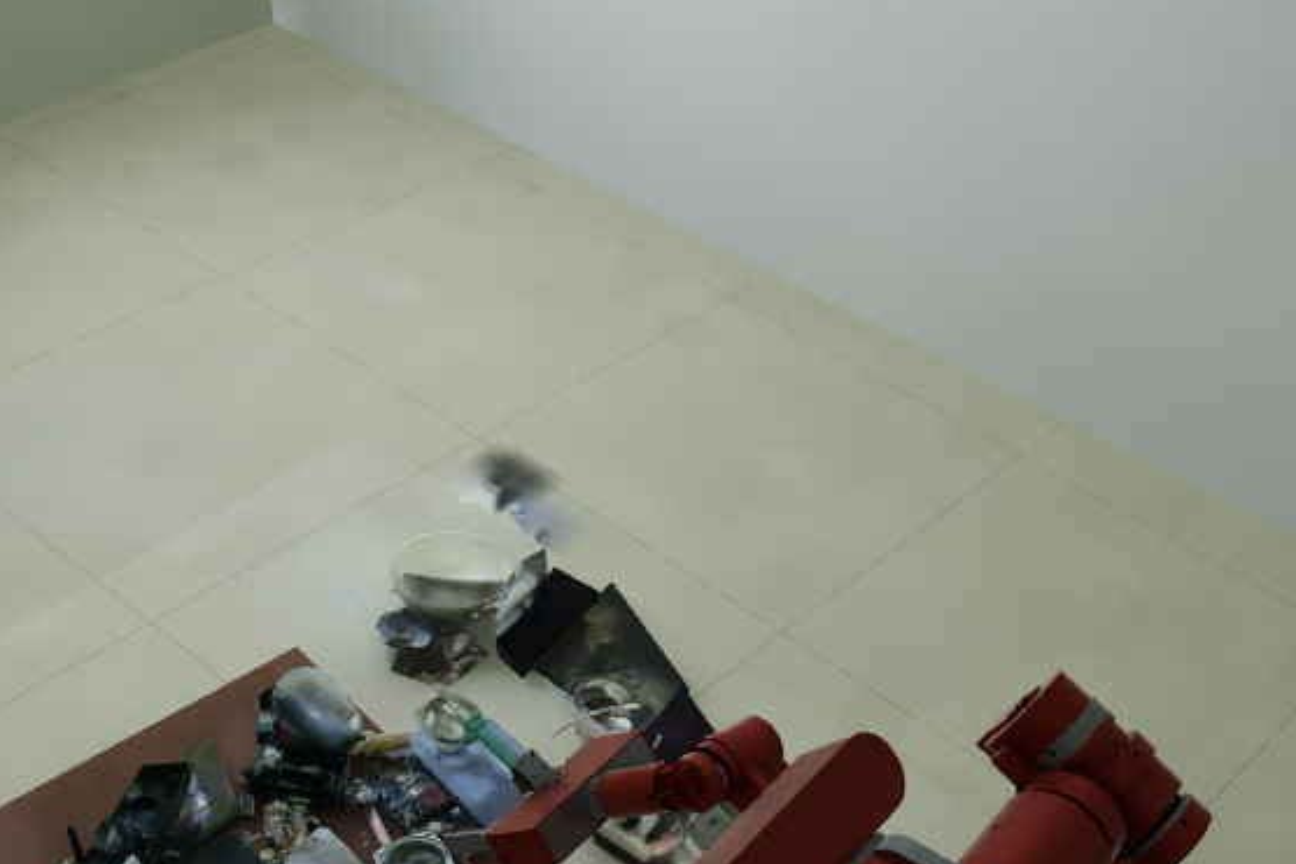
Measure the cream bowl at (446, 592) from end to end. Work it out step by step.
Real size ≈ 17.1 cm
Opposite edges: (392, 579), (509, 579)
Size in pixels = 509 − 392 = 117 px
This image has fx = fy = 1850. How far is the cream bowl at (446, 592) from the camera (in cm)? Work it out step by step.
Depth = focal length × real size / size in pixels = 1850 × 17.1 / 117 = 270.4 cm
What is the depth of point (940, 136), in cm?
310.8
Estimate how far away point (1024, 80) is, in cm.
295.4
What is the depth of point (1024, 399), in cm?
328.6
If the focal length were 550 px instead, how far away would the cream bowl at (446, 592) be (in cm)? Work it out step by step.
Depth = focal length × real size / size in pixels = 550 × 17.1 / 117 = 80.4 cm
